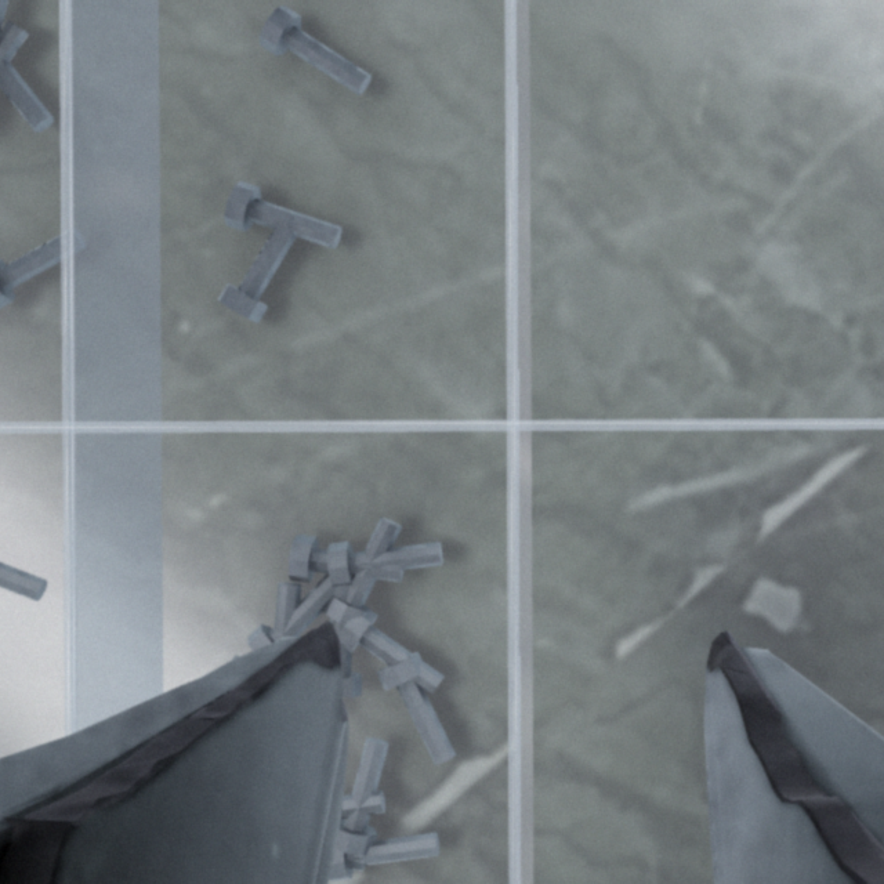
- remaining stroke from the fingertips to the point at [359, 868] (metres): 0.02
- the point at [7, 93] camera distance (metres): 0.19
- the point at [7, 93] horizontal side vs hand: left
